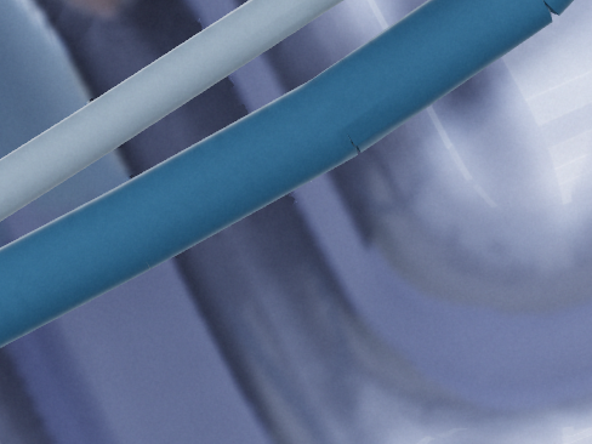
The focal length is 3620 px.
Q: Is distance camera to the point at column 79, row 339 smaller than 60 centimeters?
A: No
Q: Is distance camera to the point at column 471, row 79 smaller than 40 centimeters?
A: No
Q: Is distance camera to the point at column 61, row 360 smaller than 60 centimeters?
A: No
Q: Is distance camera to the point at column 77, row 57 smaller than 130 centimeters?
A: Yes
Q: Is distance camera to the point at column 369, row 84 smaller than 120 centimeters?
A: Yes
